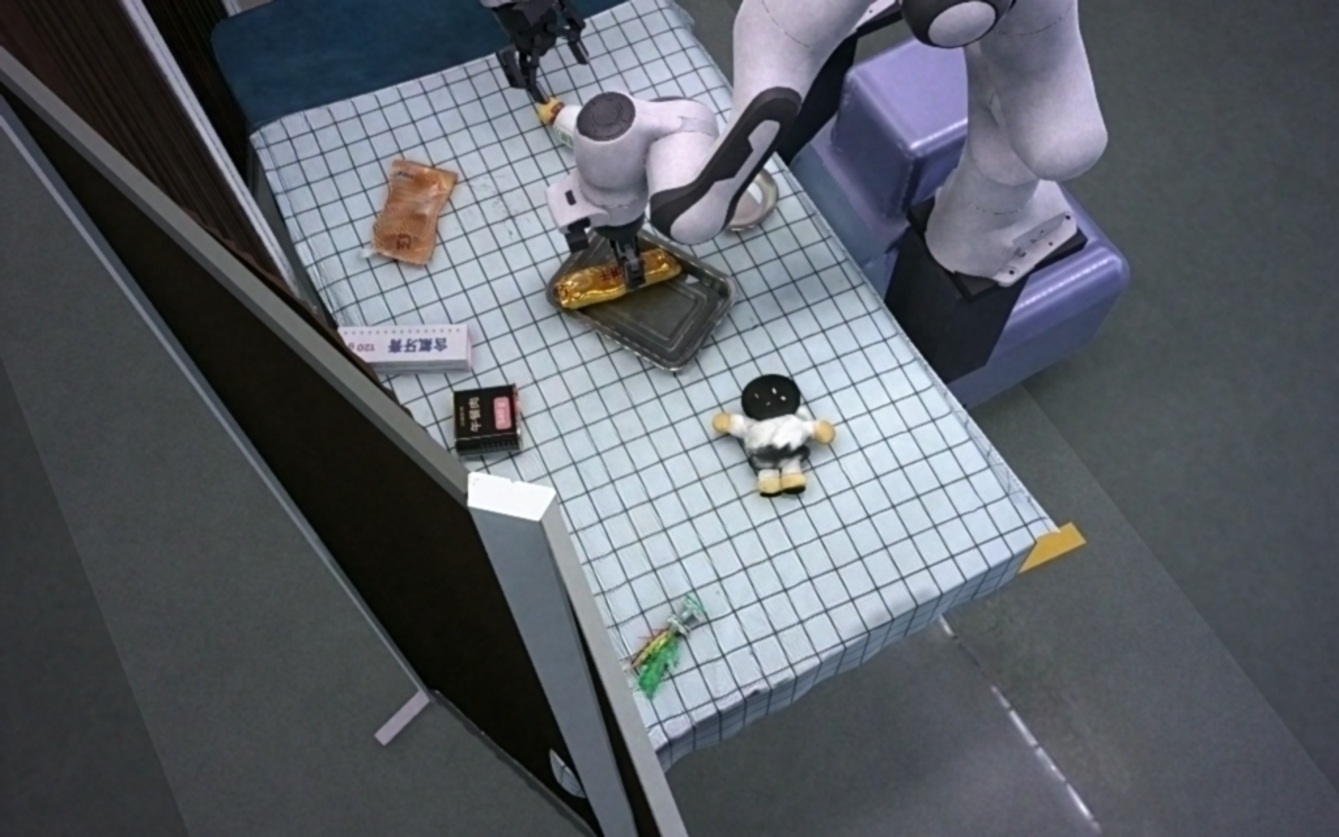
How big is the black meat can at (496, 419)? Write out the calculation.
True span ~ 8.9 cm
Endpoints: (454, 424), (520, 417)
Span in the image = sqrt((520 - 454)**2 + (424 - 417)**2) = 66 px
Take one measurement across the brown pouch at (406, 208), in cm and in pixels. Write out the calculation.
True span ~ 8.7 cm
Endpoints: (385, 202), (437, 219)
Span in the image = sqrt((437 - 385)**2 + (219 - 202)**2) = 55 px
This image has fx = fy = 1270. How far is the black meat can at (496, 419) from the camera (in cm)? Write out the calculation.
Depth = focal length * true span / span in the image = 1270 * 8.9 / 66 = 171.3 cm
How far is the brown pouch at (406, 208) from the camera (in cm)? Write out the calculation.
Depth = focal length * true span / span in the image = 1270 * 8.7 / 55 = 200.9 cm
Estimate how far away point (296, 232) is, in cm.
188.8
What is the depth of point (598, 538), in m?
1.68
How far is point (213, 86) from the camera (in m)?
2.56
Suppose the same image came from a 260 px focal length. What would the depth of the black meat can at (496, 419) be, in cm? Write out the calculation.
Depth = focal length * true span / span in the image = 260 * 8.9 / 66 = 35.1 cm
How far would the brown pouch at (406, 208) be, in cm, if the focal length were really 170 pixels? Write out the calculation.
Depth = focal length * true span / span in the image = 170 * 8.7 / 55 = 26.9 cm
